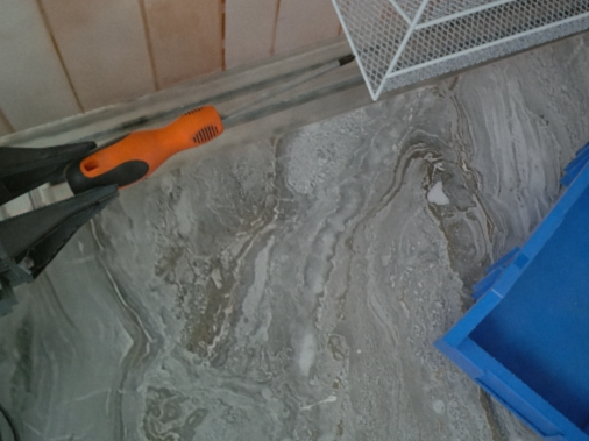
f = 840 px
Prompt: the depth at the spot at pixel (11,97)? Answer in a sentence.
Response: The range from the camera to the spot at pixel (11,97) is 70 centimeters.

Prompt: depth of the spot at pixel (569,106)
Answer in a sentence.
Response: The picture puts the spot at pixel (569,106) at a depth of 76 centimeters.

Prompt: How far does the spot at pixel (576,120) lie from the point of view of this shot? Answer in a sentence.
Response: The spot at pixel (576,120) lies at roughly 76 centimeters from the camera.

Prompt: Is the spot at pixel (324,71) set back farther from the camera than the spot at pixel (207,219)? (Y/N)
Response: N.

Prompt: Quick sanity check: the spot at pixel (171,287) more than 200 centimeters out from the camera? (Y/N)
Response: N.

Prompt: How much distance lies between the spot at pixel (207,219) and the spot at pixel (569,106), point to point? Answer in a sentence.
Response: The straight-line distance between the spot at pixel (207,219) and the spot at pixel (569,106) is 35 centimeters.

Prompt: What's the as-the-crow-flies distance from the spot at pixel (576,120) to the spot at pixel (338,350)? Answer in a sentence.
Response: The direct distance between the spot at pixel (576,120) and the spot at pixel (338,350) works out to 31 centimeters.

